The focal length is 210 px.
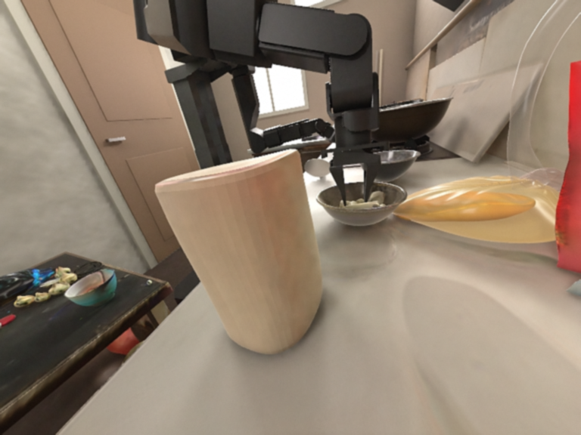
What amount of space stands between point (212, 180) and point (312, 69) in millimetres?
338

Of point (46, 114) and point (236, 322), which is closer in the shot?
point (236, 322)

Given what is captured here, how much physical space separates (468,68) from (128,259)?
224.0cm

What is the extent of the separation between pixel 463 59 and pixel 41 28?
6.932 ft

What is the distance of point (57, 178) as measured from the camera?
1231 mm

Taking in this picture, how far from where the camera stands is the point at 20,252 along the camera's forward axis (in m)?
1.096

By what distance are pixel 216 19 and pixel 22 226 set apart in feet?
5.175

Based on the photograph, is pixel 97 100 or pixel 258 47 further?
pixel 97 100

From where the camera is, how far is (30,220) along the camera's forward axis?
3.710 feet

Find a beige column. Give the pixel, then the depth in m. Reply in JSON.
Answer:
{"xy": [252, 260], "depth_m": 0.132}

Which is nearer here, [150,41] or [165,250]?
[150,41]

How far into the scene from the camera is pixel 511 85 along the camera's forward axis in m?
0.514

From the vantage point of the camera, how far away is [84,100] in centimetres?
132.2

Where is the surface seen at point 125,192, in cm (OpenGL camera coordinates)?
(-122.8, 18.3, -154.3)

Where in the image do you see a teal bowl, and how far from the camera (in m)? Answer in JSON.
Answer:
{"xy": [97, 297], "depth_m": 0.629}

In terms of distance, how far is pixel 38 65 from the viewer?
3.770 feet

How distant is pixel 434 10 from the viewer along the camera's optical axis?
3.951 ft

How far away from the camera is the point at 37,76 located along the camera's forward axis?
1157 millimetres

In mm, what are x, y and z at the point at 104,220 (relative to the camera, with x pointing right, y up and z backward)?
(-1299, -24, -1447)
